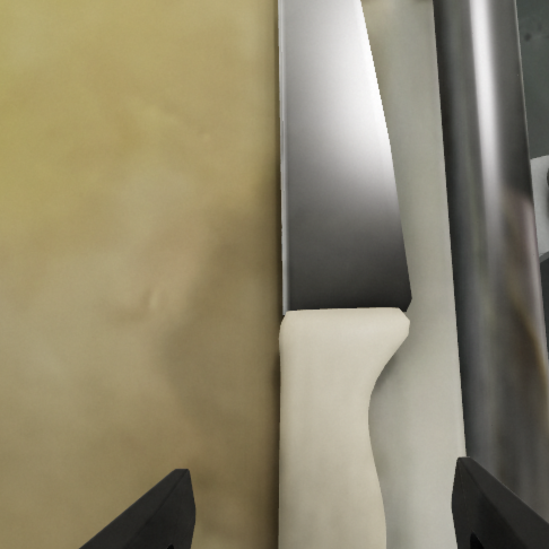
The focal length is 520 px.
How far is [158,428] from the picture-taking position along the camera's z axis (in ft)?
0.534

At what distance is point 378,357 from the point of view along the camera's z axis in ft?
0.464

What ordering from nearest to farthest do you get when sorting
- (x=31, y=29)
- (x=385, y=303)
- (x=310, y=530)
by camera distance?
(x=310, y=530)
(x=385, y=303)
(x=31, y=29)

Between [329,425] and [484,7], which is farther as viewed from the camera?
[484,7]

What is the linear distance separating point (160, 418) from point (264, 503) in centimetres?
4.2

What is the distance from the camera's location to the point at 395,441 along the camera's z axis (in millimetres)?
153

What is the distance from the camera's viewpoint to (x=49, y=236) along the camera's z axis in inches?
7.12

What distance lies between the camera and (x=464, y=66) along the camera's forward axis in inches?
7.31

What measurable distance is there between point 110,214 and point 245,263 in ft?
0.159

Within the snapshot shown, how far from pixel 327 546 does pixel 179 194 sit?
0.118 metres

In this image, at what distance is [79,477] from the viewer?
0.533 ft

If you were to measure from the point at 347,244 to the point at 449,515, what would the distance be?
88 mm

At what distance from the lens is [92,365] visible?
0.170m

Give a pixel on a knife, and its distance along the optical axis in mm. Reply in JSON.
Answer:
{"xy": [332, 120], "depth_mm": 166}

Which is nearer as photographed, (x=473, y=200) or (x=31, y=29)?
(x=473, y=200)

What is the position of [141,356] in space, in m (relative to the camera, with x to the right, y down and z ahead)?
(-0.042, 0.026, 0.168)

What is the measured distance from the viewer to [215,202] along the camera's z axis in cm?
17.7

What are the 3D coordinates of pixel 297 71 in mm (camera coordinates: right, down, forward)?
(8, -65, 171)
